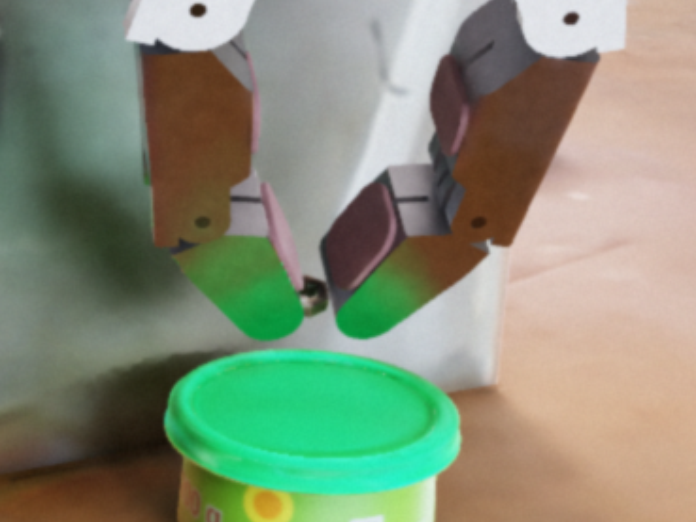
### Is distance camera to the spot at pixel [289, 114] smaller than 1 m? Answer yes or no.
yes

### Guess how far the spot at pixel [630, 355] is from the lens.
about 0.903 m

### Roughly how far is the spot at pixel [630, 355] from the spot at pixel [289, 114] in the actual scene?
about 0.211 m

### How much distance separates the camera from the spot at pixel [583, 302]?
about 0.956 m

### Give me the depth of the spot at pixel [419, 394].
about 0.741 m

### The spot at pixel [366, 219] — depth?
about 0.699 m

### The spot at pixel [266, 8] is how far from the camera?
about 0.749 m

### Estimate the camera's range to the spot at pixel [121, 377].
about 0.769 m

